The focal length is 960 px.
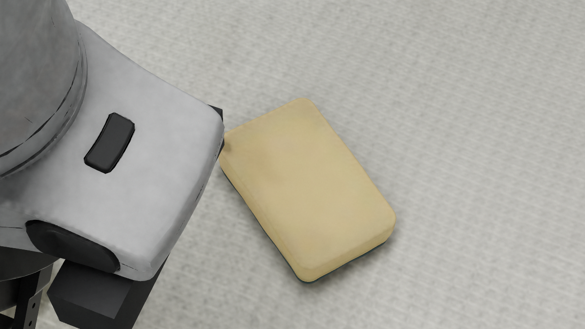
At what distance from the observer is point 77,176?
0.306 m

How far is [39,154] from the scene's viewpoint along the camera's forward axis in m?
0.303

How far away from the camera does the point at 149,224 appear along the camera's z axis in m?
0.307

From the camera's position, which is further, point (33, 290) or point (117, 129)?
point (33, 290)

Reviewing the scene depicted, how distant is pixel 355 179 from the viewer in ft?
2.028

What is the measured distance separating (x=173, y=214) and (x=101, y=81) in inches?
2.05

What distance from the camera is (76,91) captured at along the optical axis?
1.024 feet

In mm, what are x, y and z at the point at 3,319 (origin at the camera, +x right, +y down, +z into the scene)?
(-126, 68, 419)

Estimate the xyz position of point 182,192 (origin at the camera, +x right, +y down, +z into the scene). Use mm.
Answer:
(-36, 9, 316)

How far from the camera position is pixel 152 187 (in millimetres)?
312

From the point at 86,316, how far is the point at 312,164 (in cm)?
31.5

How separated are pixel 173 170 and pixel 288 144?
317 millimetres

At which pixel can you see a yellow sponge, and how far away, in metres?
[327,226], 0.600 metres

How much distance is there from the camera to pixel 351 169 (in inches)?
24.49

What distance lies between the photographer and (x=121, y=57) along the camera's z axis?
329 mm

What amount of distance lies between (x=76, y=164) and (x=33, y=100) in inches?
1.09

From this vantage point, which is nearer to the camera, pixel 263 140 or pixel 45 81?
pixel 45 81

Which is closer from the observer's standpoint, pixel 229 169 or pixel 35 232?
pixel 35 232
